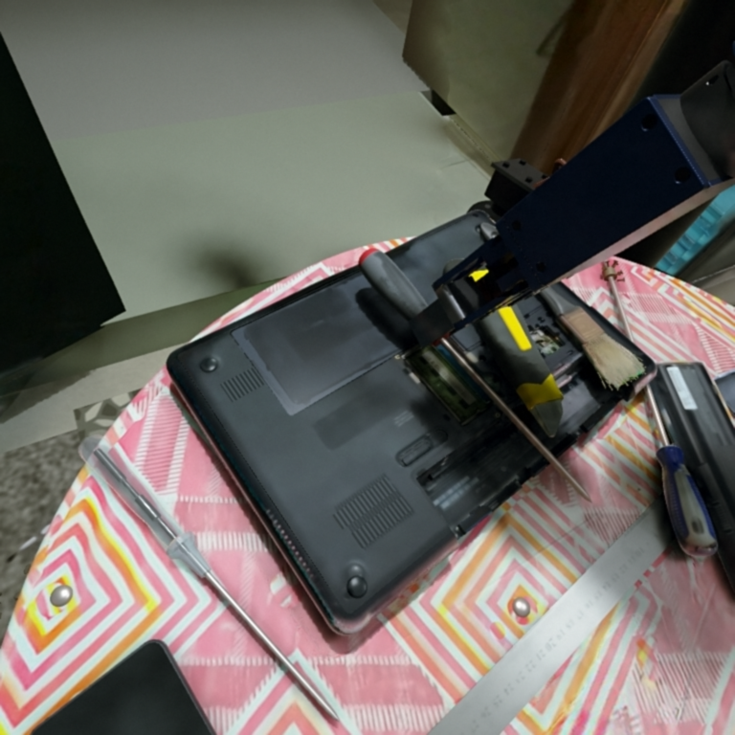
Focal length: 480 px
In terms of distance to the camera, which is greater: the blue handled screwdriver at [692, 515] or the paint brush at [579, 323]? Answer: It would be the paint brush.
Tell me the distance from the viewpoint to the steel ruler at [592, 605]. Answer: The steel ruler at [592, 605] sits about 32.3 cm away.
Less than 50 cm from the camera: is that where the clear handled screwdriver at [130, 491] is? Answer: yes
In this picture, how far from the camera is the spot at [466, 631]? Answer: 30.6 cm or so.
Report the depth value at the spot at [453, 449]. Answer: Looks like 33.6 cm.
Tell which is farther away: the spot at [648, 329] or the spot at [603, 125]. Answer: That's the spot at [603, 125].
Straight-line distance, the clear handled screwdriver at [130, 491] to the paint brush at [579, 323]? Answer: It comes to 36.0 cm.
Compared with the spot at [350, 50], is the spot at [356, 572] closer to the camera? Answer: yes
